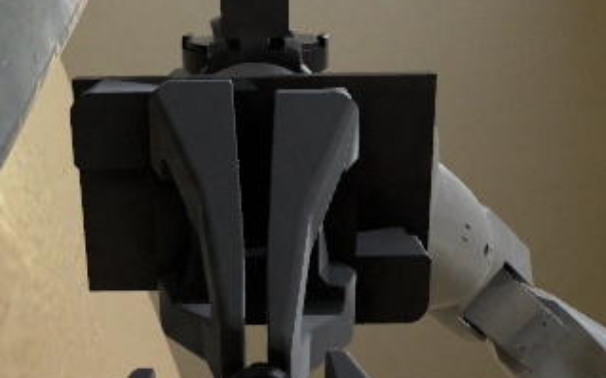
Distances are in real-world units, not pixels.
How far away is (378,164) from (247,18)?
57mm

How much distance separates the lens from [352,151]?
16.6 cm

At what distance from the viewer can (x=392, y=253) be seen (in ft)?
0.619

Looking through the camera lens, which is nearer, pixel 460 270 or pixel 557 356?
pixel 460 270

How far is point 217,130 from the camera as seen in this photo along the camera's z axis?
0.149 meters

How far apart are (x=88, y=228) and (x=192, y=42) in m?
0.122

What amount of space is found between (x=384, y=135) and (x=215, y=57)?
8.2 cm

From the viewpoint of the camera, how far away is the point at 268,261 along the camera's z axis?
0.402ft

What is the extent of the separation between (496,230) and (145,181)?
464 mm

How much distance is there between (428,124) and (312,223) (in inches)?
2.92

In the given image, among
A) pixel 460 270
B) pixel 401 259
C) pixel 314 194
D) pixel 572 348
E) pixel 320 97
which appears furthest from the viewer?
pixel 572 348

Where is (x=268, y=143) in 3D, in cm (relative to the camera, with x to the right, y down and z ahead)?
(-0.9, -1.2, 17.5)

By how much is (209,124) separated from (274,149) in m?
0.015

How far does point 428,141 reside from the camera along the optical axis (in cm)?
20.0

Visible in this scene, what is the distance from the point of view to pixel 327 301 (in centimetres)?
17.3

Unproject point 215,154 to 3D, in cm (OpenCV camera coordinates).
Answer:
(-1.8, -0.7, 14.2)

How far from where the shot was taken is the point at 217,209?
0.422 ft

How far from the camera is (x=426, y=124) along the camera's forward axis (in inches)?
7.82

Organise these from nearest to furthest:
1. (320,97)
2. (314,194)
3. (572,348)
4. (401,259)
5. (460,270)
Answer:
(314,194), (320,97), (401,259), (460,270), (572,348)

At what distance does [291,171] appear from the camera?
0.143 meters

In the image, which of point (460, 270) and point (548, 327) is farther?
point (548, 327)

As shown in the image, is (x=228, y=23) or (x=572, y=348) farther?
(x=572, y=348)

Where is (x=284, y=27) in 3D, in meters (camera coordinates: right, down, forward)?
(-0.006, -0.048, 0.202)
